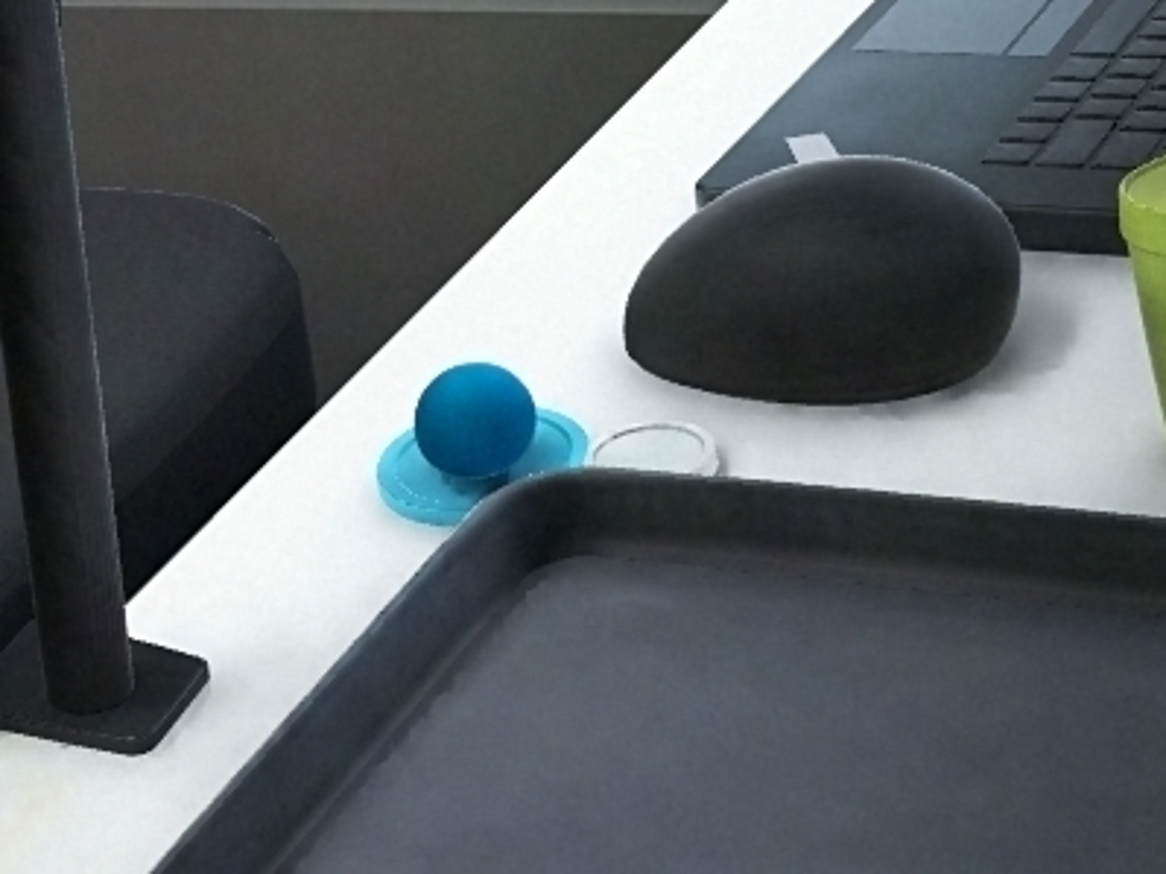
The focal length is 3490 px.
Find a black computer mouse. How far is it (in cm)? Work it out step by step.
Location: (793, 244)
Opposite edges: (637, 280), (1019, 280)
Apparent size = 1019 - 637 = 382 px
Actual size ≈ 12.0 cm
Distance from the camera = focal length × actual size / apparent size = 3490 × 12.0 / 382 = 109.6 cm
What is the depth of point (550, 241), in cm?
122.6
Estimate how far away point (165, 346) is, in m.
1.863
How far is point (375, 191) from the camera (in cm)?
218.4
